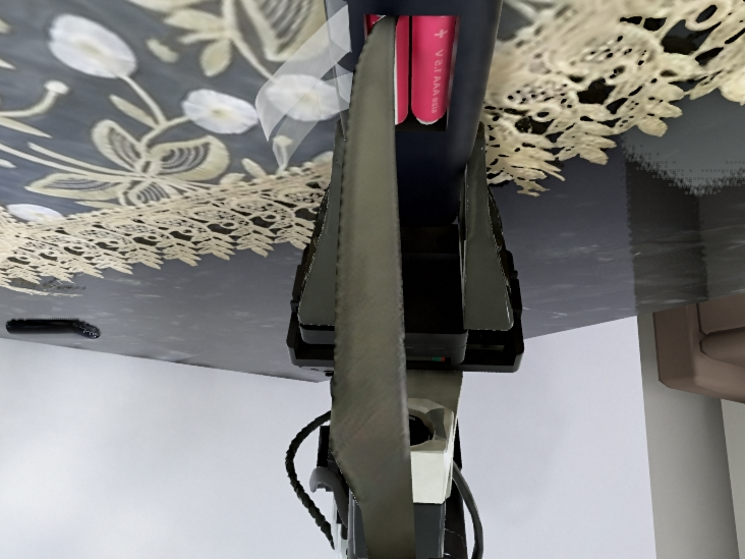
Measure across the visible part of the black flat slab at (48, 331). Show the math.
Real size ~ 7.6 cm
Edges: (9, 331), (95, 331)
Apparent size = 95 - 9 = 86 px
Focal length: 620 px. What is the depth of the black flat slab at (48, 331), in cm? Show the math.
Depth = focal length * real size / apparent size = 620 * 7.6 / 86 = 54.8 cm
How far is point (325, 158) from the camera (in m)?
0.250
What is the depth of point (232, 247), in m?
0.351
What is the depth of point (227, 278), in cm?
41.6
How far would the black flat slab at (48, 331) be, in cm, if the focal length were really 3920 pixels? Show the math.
Depth = focal length * real size / apparent size = 3920 * 7.6 / 86 = 346.4 cm
